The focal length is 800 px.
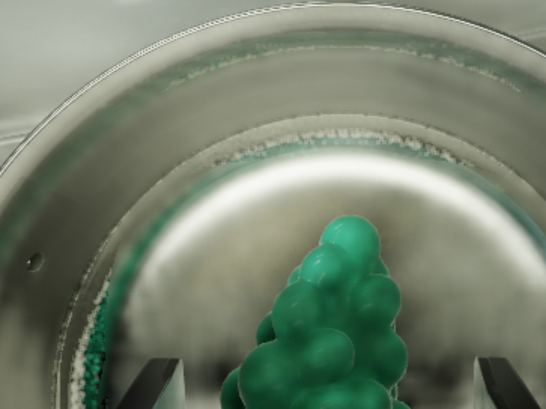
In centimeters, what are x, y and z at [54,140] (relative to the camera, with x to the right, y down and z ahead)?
(-3.4, -1.0, 12.8)

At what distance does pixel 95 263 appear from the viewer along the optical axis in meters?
0.173

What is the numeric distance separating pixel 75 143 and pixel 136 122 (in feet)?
0.041

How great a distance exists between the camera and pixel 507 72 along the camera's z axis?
0.127m

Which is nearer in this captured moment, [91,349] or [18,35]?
[18,35]

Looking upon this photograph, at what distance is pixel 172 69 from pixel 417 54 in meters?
0.040

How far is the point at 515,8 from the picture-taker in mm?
174

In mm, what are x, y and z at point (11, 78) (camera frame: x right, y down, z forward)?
(-53, -25, 169)

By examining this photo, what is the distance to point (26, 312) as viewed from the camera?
15.0 cm

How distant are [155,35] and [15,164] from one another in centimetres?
4.6

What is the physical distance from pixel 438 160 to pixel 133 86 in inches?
3.06

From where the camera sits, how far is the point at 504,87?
0.437 feet

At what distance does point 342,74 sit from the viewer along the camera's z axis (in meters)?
0.148

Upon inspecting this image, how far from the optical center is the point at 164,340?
0.182 m

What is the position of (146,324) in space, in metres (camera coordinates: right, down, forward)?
(-0.029, 0.027, 0.183)

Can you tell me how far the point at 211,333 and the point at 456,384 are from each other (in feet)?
0.185

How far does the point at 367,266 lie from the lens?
0.508 ft

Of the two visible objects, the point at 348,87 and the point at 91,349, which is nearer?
the point at 348,87

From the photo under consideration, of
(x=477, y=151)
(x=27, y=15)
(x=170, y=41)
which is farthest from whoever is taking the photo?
(x=477, y=151)

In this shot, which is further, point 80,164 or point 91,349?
point 91,349

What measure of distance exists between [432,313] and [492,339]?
0.048ft

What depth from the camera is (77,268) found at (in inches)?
6.50

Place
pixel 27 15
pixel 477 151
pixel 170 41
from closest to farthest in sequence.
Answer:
pixel 170 41
pixel 27 15
pixel 477 151
